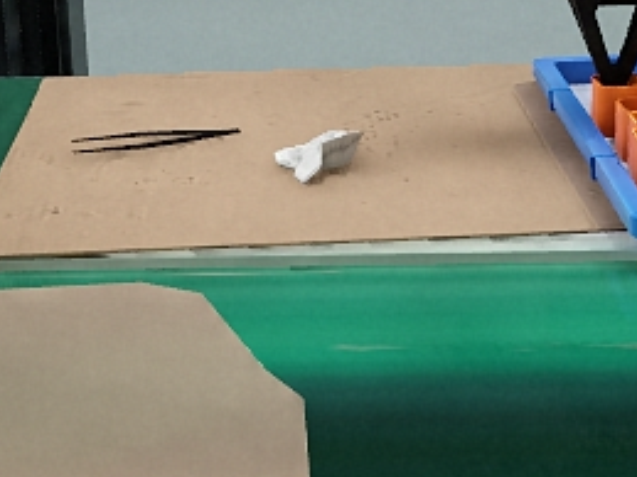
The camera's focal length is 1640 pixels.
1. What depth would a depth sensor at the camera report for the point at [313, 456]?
27.9 inches
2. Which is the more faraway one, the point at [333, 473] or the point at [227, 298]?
the point at [227, 298]
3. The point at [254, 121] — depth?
45.2 inches
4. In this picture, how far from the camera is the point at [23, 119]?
46.5 inches
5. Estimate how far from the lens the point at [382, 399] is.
29.9 inches
